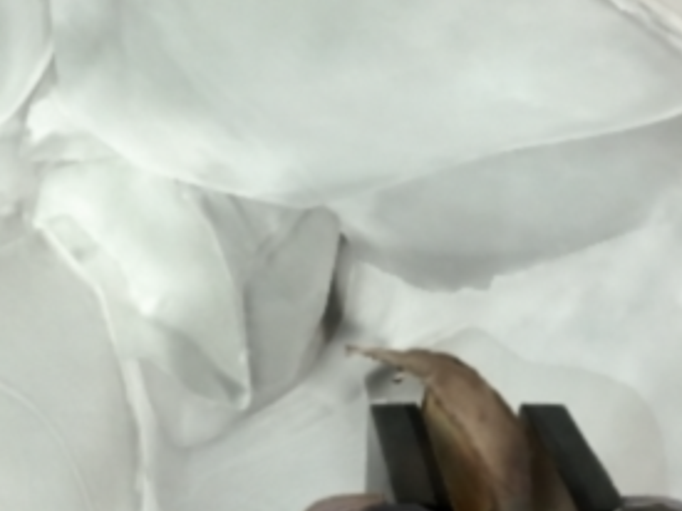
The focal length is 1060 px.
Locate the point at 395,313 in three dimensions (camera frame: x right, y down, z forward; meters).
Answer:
(0.030, 0.032, 0.587)

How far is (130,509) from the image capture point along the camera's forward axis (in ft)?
1.251

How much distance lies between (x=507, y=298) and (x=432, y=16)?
0.659ft

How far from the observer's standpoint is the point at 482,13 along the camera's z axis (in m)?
0.272

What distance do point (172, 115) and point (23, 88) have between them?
7.0 centimetres

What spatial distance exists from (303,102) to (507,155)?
0.085m

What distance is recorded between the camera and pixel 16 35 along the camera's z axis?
1.228 feet

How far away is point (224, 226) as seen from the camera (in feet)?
2.000

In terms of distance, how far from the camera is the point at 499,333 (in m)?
0.461

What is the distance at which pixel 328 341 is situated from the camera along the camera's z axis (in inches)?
26.53

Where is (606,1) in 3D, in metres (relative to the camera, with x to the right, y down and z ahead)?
(0.063, -0.060, 0.252)

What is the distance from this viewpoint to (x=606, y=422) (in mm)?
366

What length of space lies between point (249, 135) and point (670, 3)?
0.184m

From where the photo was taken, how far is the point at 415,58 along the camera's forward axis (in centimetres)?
30.1

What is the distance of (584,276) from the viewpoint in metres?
0.402

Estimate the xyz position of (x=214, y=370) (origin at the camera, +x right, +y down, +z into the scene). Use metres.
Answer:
(-0.069, 0.063, 0.572)
